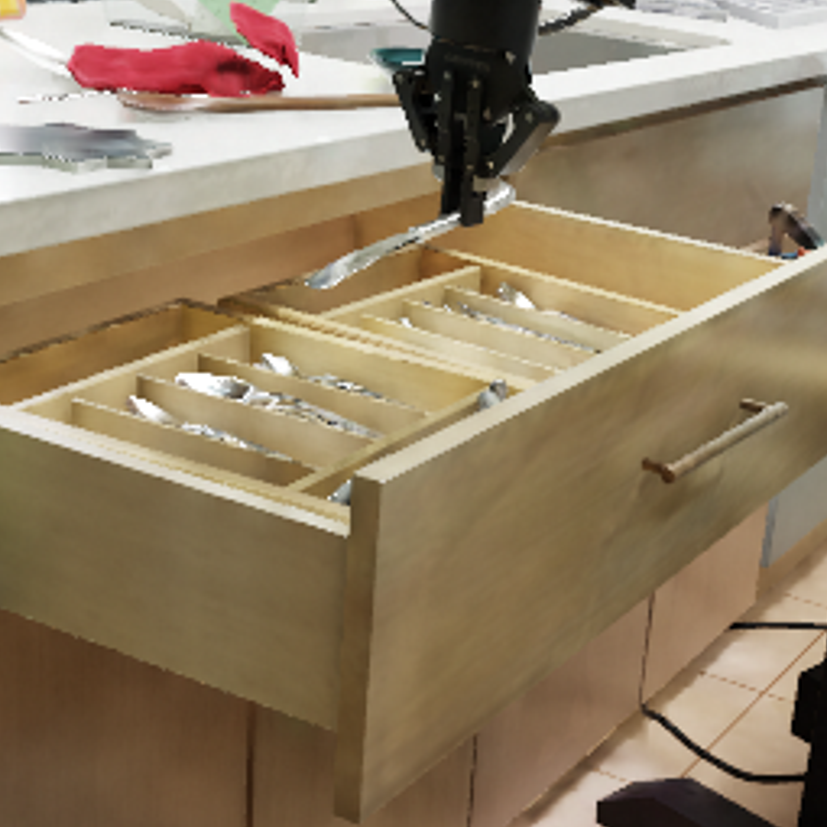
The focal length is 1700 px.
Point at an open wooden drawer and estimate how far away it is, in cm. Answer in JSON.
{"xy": [436, 608], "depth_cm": 93.0}
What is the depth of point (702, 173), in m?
2.092
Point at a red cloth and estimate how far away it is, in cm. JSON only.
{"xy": [235, 76], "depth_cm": 150.2}
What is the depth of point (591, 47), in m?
2.423
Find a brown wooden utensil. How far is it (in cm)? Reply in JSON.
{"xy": [196, 105], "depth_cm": 138.8}
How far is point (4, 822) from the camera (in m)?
1.237
